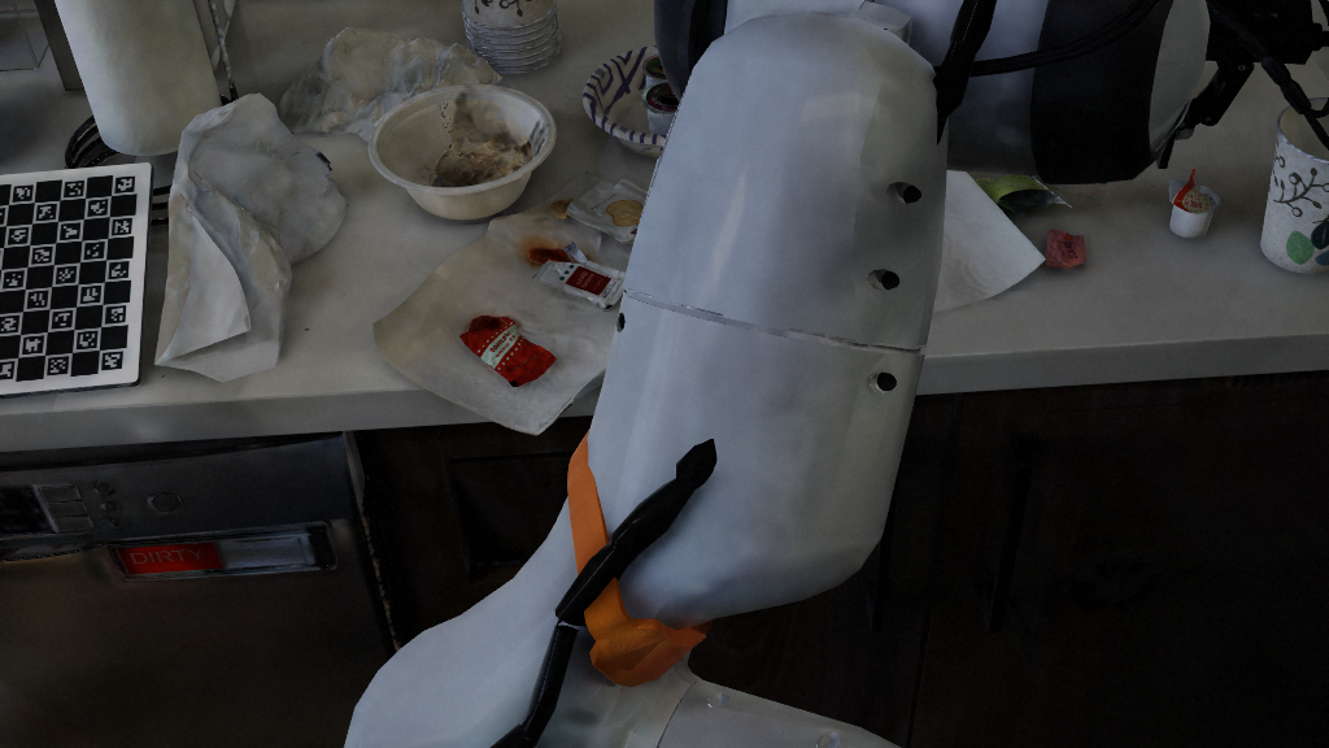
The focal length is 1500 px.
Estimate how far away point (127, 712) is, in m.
1.369
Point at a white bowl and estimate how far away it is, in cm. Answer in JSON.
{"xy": [401, 144], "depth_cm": 127.7}
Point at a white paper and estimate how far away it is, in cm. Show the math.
Pixel: (243, 259)
Opposite edges: (168, 223), (314, 253)
Size in the image = √((314 - 168)² + (253 - 223)²) = 149 px
True size ≈ 11.9 cm
Distance = focal length × true size / size in the image = 1500 × 11.9 / 149 = 119.8 cm
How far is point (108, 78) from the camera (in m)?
1.211
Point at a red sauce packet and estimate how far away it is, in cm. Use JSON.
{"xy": [509, 359], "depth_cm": 112.0}
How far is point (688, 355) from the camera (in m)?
0.497
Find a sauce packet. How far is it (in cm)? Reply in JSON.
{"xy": [584, 273], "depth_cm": 118.5}
